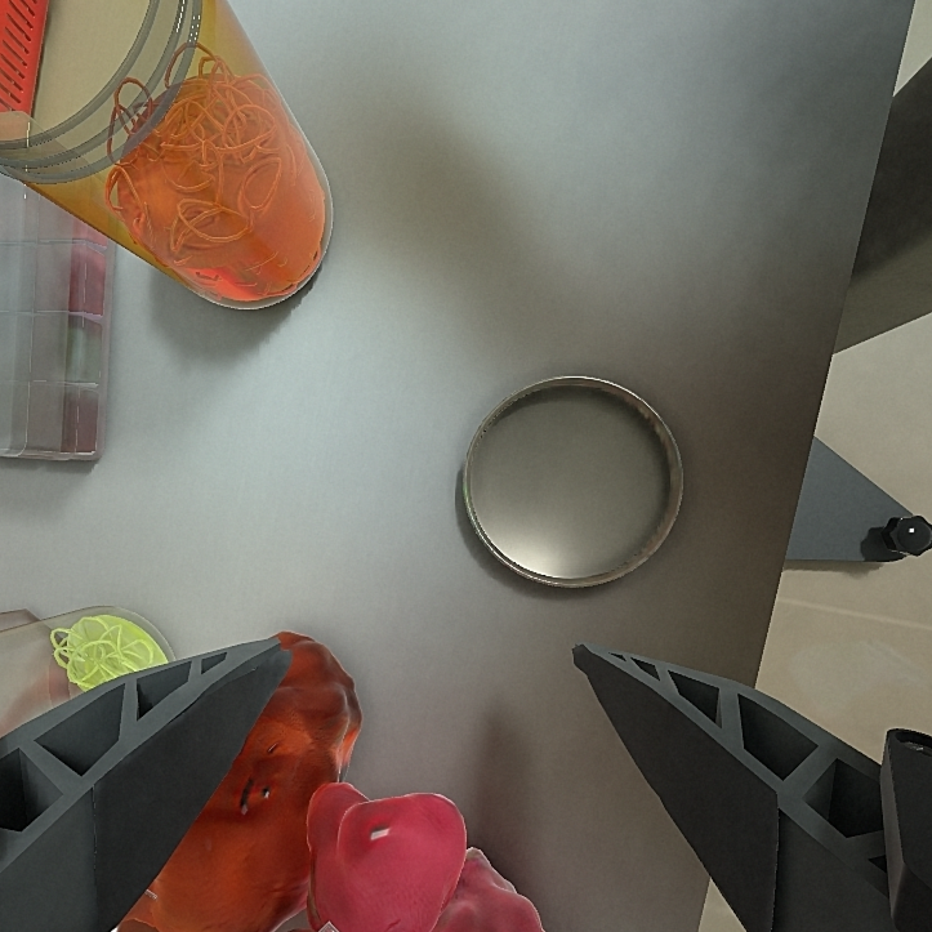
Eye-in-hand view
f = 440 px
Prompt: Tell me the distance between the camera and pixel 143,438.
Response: 21.8 cm

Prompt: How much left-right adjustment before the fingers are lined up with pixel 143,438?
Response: 14.4 cm to the left

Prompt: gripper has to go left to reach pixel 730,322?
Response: no

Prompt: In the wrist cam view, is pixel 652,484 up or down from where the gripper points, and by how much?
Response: 4.2 cm up

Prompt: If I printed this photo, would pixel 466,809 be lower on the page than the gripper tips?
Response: yes

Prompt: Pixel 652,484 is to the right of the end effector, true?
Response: yes

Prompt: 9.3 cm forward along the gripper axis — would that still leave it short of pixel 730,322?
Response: no

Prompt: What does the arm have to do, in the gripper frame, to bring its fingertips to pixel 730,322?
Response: 11.8 cm to the right, 10.6 cm up, 6.3 cm forward

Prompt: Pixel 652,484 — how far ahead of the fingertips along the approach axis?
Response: 5.7 cm

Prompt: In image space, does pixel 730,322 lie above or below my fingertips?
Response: above

